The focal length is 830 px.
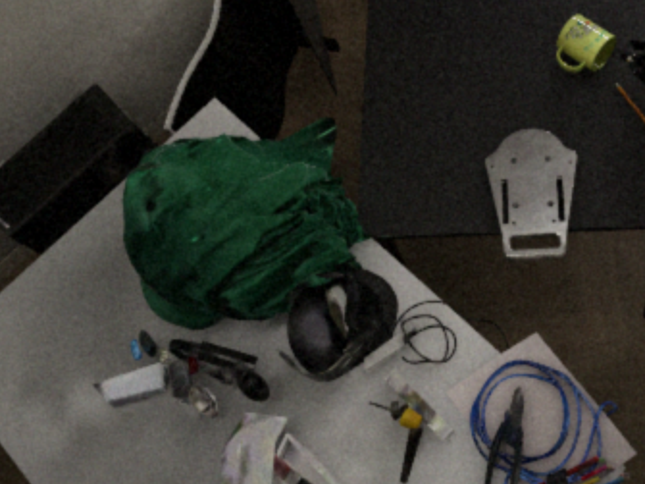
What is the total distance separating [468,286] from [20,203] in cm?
122.6

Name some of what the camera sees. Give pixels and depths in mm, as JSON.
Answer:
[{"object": "green cloth", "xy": [226, 203], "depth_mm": 1630}, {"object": "paper sheet", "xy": [549, 407], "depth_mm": 1523}, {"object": "yellow mug", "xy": [574, 39], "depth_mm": 1660}]

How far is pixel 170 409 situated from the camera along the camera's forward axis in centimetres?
173.3

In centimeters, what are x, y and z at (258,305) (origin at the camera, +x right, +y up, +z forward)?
(-11.6, -12.2, 166.7)

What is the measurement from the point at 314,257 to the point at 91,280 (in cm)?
53.3

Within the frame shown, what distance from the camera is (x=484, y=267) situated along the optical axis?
2.415 meters

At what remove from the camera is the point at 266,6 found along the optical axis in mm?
2589

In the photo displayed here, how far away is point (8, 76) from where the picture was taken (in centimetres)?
234.2

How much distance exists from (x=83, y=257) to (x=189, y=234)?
1.266 ft

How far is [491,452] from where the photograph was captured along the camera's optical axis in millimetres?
1507

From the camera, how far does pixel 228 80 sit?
7.850 feet

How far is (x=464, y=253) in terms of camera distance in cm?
244.5

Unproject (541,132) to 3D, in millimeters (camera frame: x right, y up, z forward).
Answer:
(455, 228, 1669)

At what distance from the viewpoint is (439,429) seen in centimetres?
154.1

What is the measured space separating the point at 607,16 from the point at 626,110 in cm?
24.0
